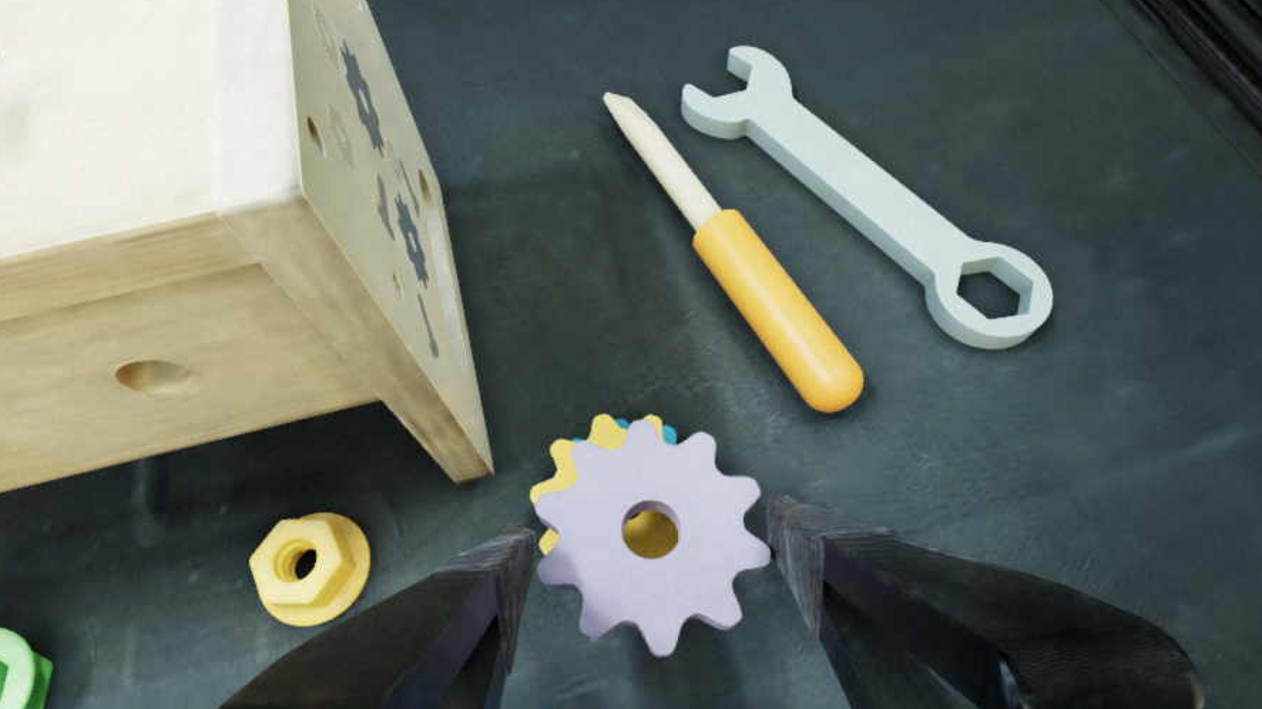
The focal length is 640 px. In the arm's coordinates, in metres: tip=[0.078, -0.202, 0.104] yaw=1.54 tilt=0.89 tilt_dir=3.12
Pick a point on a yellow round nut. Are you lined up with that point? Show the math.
Yellow round nut: at (277, 594)
Spot straight below the gripper: (649, 551)
Offset right in the picture ≈ -0.105 m
Offset up in the picture ≈ -0.003 m
Picture right, in the arm's axes = (cos(yaw), sin(yaw)) = (cos(1.54), sin(1.54)) = (0.031, 1.000)
Picture up, in the arm's axes = (-sin(yaw), cos(yaw)) = (-1.000, 0.031)
Move = offset right * picture right + offset up * picture up = -0.105 * (0.031, 1.000) + (-0.003) * (-1.000, 0.031) = (0.000, -0.105) m
Target = tip + move = (0.078, -0.202) + (0.000, -0.105) = (0.078, -0.307) m
Length of the move = sqrt(0.000^2 + (-0.105)^2) = 0.105 m
Lined up (within 0.02 m)? 0.105 >= 0.02, so no
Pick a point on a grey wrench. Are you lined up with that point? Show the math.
Grey wrench: at (896, 222)
Spot straight below the gripper: (649, 551)
Offset right in the picture ≈ 0.098 m
Offset up in the picture ≈ 0.112 m
Picture right, in the arm's axes = (cos(yaw), sin(yaw)) = (cos(1.54), sin(1.54)) = (0.031, 1.000)
Picture up, in the arm's axes = (-sin(yaw), cos(yaw)) = (-1.000, 0.031)
Move = offset right * picture right + offset up * picture up = 0.098 * (0.031, 1.000) + 0.112 * (-1.000, 0.031) = (-0.109, 0.101) m
Target = tip + move = (0.078, -0.202) + (-0.109, 0.101) = (-0.031, -0.101) m
Length of the move = sqrt((-0.109)^2 + 0.101^2) = 0.149 m
Lined up (within 0.02 m)? 0.149 >= 0.02, so no
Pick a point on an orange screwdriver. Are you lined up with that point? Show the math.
Orange screwdriver: at (802, 349)
Spot straight below the gripper: (649, 551)
Offset right in the picture ≈ 0.053 m
Offset up in the picture ≈ 0.060 m
Picture right, in the arm's axes = (cos(yaw), sin(yaw)) = (cos(1.54), sin(1.54)) = (0.031, 1.000)
Picture up, in the arm's axes = (-sin(yaw), cos(yaw)) = (-1.000, 0.031)
Move = offset right * picture right + offset up * picture up = 0.053 * (0.031, 1.000) + 0.060 * (-1.000, 0.031) = (-0.058, 0.055) m
Target = tip + move = (0.078, -0.202) + (-0.058, 0.055) = (0.020, -0.147) m
Length of the move = sqrt((-0.058)^2 + 0.055^2) = 0.080 m
Lined up (within 0.02 m)? 0.080 >= 0.02, so no
